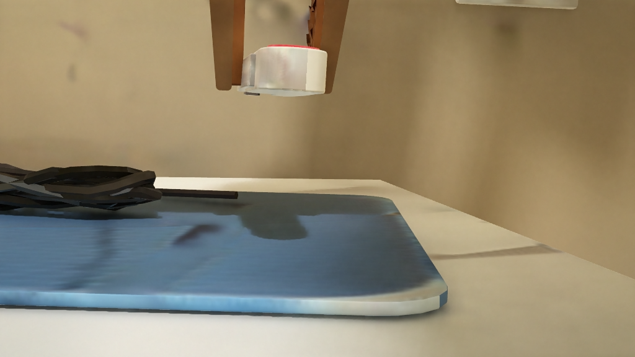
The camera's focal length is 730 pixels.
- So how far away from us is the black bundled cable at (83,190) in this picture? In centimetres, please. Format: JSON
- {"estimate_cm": 21.8}
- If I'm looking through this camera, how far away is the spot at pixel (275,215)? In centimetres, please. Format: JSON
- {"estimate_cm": 24.4}
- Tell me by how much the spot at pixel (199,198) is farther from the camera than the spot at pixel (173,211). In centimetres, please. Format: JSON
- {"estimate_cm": 3.9}
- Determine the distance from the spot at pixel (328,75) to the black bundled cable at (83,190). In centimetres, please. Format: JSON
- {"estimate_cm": 8.1}
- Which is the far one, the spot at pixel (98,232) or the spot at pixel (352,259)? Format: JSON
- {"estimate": "spot at pixel (98,232)"}
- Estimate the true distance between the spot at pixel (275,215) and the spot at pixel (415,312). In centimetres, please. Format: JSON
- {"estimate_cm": 11.2}
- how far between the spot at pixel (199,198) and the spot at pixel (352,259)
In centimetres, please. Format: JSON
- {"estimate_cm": 12.7}
